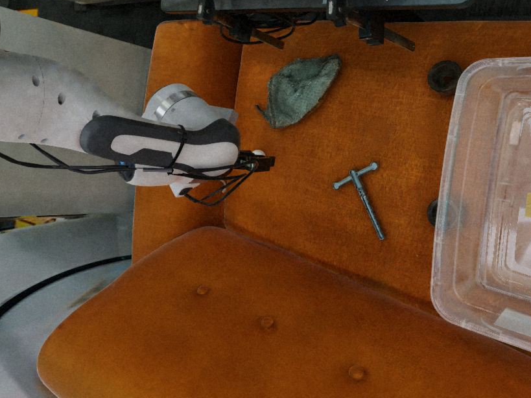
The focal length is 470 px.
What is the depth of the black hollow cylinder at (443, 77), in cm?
83.3
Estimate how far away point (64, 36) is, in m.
1.126
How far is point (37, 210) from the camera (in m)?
1.131
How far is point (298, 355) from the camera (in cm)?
78.1
